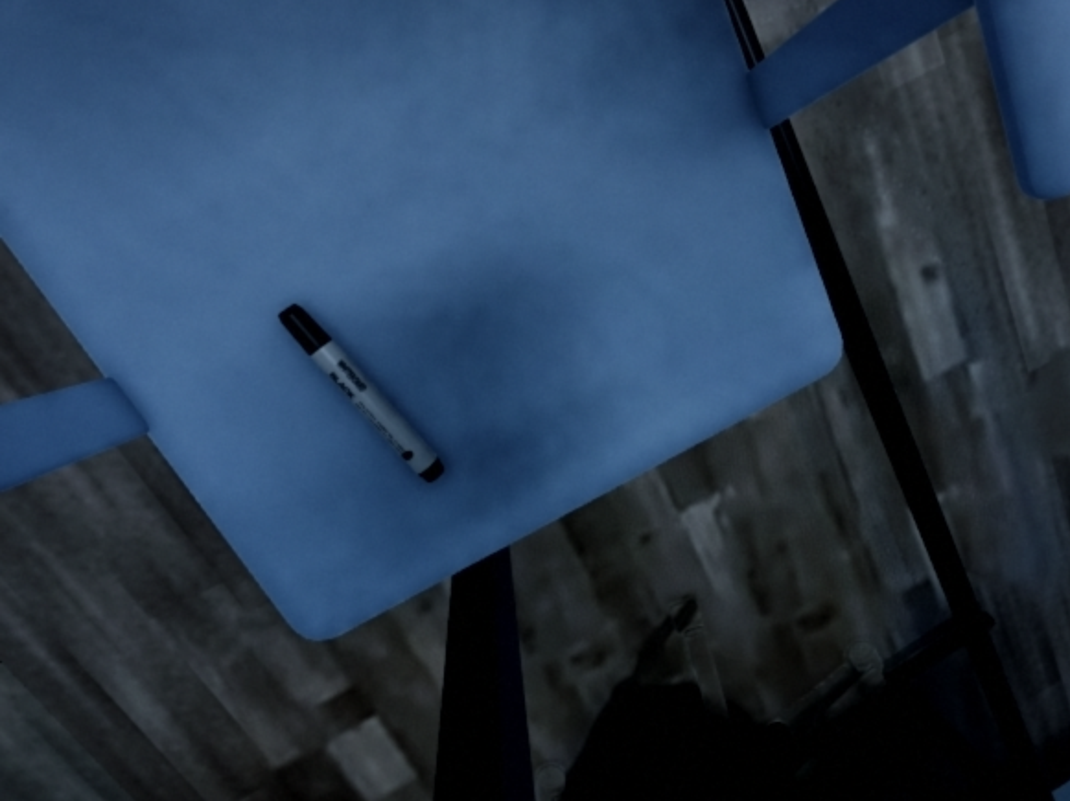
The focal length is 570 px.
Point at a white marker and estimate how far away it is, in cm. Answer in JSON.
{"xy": [374, 415], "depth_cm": 35.8}
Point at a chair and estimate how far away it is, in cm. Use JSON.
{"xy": [474, 139], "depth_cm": 35.2}
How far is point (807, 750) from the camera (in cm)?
100.1
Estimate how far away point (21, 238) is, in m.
0.318
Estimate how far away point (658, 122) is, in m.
0.371
